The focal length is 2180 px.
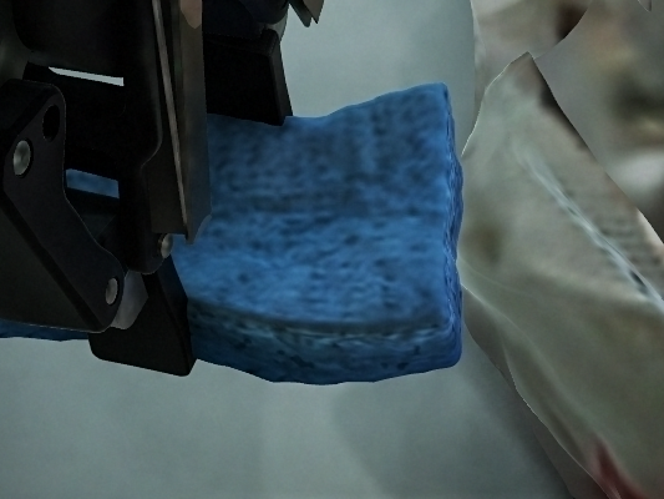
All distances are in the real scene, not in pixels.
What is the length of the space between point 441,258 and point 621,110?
0.751 ft

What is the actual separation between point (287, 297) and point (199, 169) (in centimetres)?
4.1

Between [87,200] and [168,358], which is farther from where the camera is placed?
[168,358]

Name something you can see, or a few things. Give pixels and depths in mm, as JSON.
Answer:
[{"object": "blue sponge", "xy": [304, 216], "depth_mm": 434}]

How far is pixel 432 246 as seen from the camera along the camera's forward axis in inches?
16.76

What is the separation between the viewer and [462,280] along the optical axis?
56.0cm

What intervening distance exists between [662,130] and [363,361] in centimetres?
24.2

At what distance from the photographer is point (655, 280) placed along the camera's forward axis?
0.535 meters

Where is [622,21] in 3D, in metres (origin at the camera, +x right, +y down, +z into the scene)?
(0.088, -0.069, 0.662)

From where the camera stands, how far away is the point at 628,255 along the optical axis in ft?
1.767

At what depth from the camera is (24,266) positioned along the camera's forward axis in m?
0.356

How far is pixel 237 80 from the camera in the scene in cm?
44.2

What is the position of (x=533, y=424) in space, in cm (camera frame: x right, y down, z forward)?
(5.2, 4.5, 56.0)

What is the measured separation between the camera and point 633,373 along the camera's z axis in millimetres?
522

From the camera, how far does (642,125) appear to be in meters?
0.636

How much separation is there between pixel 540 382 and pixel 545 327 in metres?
0.015

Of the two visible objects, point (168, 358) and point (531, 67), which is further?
point (531, 67)

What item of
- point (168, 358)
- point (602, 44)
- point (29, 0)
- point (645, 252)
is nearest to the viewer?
point (29, 0)
